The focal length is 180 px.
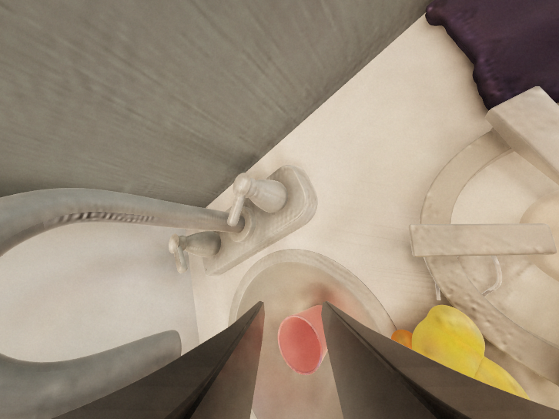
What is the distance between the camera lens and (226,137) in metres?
0.176

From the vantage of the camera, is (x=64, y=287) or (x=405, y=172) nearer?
(x=405, y=172)

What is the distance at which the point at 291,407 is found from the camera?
0.166m

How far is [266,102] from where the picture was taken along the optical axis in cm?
15.8

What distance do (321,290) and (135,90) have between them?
23.1 cm

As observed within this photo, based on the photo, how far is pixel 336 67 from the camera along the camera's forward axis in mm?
150

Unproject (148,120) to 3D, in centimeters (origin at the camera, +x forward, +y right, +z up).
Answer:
(14.2, -9.8, 6.8)

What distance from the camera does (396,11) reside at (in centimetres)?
12.8

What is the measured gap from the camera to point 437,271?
0.098 metres

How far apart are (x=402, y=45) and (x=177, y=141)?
0.202 metres

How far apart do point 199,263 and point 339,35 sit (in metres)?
0.273

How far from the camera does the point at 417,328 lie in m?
0.093

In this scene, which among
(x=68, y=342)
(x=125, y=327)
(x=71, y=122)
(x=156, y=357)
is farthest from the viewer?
(x=125, y=327)

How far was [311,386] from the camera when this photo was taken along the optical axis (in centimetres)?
17.7

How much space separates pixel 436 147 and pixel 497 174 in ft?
0.110

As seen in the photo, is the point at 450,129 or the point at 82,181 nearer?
the point at 450,129

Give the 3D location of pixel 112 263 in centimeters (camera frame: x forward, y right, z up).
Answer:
(19.6, -17.2, -5.5)

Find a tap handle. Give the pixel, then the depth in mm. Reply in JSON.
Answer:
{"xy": [267, 192], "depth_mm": 143}

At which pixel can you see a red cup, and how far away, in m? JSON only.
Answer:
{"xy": [305, 331], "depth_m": 0.190}
